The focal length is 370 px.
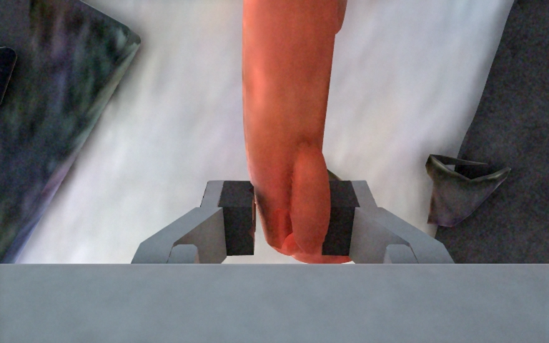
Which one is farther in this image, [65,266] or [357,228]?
[357,228]

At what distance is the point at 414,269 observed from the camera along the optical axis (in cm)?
7.0

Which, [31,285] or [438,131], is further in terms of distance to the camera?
[438,131]

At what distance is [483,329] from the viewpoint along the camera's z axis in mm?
57

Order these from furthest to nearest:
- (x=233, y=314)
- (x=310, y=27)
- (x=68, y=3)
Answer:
(x=68, y=3) → (x=310, y=27) → (x=233, y=314)

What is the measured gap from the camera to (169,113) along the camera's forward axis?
21.1 cm

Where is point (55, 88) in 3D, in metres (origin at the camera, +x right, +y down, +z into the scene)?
(-0.114, -0.043, 0.193)

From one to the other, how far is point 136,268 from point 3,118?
176 mm

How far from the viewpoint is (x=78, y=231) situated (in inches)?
8.48

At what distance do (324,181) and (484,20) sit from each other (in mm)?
174

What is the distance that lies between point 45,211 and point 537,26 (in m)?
0.288

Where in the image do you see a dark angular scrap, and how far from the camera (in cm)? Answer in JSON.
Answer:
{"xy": [453, 198], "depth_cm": 18.6}

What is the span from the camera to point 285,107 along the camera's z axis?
0.101 metres

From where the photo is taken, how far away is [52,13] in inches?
7.53

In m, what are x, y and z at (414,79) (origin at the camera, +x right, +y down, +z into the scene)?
(0.079, -0.052, 0.208)

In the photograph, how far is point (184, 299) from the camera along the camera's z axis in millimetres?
62

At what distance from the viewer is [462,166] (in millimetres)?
197

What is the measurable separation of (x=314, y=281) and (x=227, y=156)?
0.153 meters
